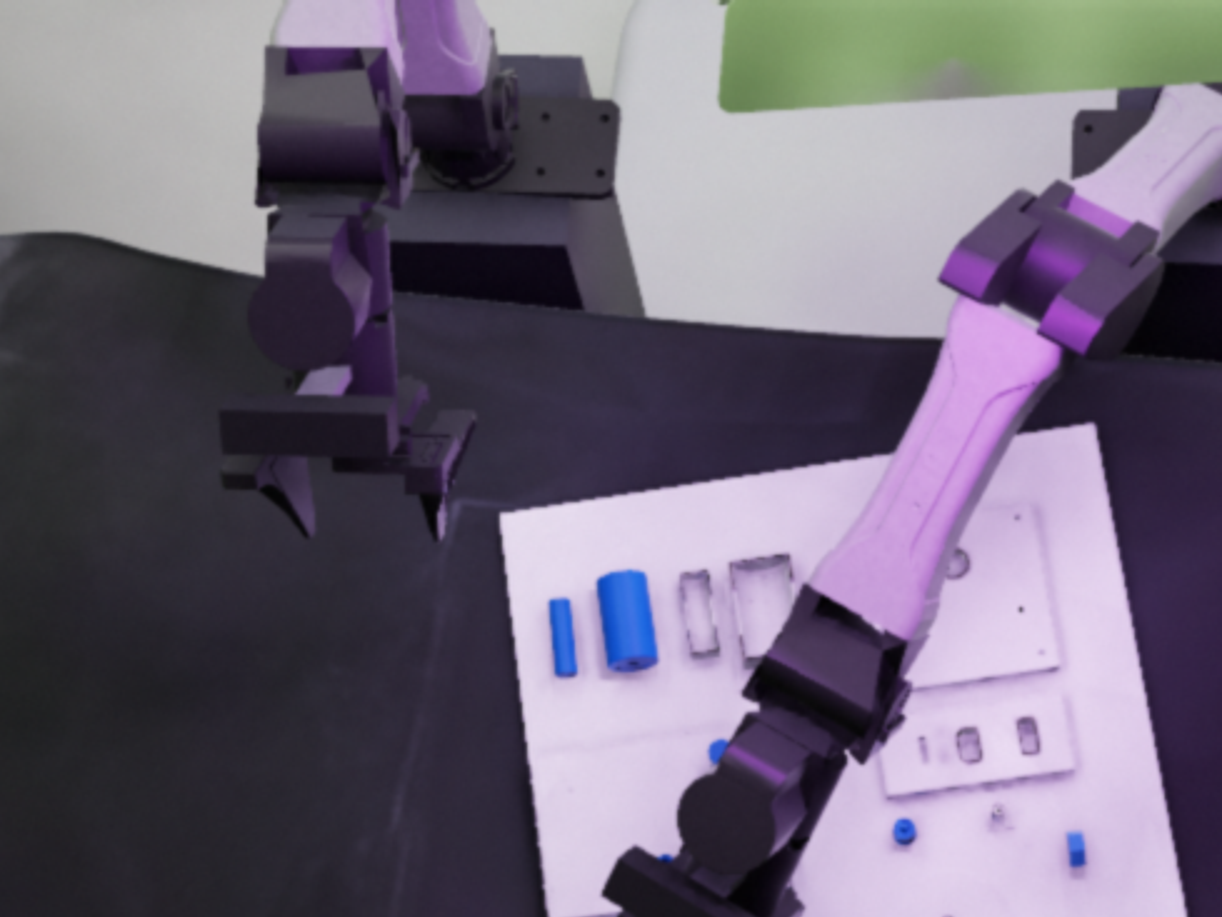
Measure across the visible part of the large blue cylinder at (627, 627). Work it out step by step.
Real size ≈ 6.4 cm
Edges: (619, 570), (634, 671)
Size in pixels = √((634 − 619)² + (671 − 570)²) = 102 px
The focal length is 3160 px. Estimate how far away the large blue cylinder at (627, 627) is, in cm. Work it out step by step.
Depth = focal length × real size / size in pixels = 3160 × 6.4 / 102 = 198.3 cm
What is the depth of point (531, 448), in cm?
205.7
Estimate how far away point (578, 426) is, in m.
2.06
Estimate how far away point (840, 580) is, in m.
1.71
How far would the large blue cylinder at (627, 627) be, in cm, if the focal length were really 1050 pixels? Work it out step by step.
Depth = focal length × real size / size in pixels = 1050 × 6.4 / 102 = 65.9 cm
